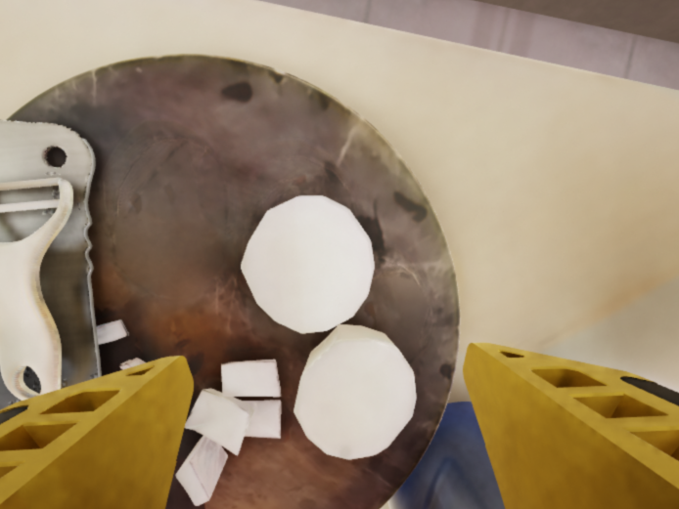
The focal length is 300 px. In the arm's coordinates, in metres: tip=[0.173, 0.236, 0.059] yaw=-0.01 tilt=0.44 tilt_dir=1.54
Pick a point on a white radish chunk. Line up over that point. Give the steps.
White radish chunk: pixel (203, 418)
Where the gripper would land: (326, 325)
Gap right in the picture ≈ -0.069 m
Gap up in the picture ≈ -0.054 m
Picture right, in the arm's axes = (cos(yaw), sin(yaw)) = (cos(-0.01), sin(-0.01)) = (1.000, -0.010)
Picture up, in the arm's axes = (-sin(yaw), cos(yaw)) = (0.010, 1.000)
Move = gap right × picture right + gap up × picture up = -0.069 × (1.000, -0.010) + (-0.054) × (0.010, 1.000) = (-0.070, -0.053) m
Goal = tip + move = (0.173, 0.236) + (-0.070, -0.053) = (0.103, 0.183) m
Length of the move = √((-0.070)² + (-0.053)²) = 0.088 m
Lined up already (within 0.02 m)? 0.088 ≥ 0.02, so no
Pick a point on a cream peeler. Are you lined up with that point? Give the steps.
Cream peeler: pixel (17, 273)
Where the gripper would land: (326, 325)
Gap right in the picture ≈ -0.153 m
Gap up in the picture ≈ 0.030 m
Picture right, in the arm's axes = (cos(yaw), sin(yaw)) = (cos(-0.01), sin(-0.01)) = (1.000, -0.010)
Picture up, in the arm's axes = (-sin(yaw), cos(yaw)) = (0.010, 1.000)
Move = gap right × picture right + gap up × picture up = -0.153 × (1.000, -0.010) + 0.030 × (0.010, 1.000) = (-0.153, 0.032) m
Goal = tip + move = (0.173, 0.236) + (-0.153, 0.032) = (0.020, 0.268) m
Length of the move = √((-0.153)² + 0.032²) = 0.156 m
Lined up (within 0.02 m)? 0.156 ≥ 0.02, so no
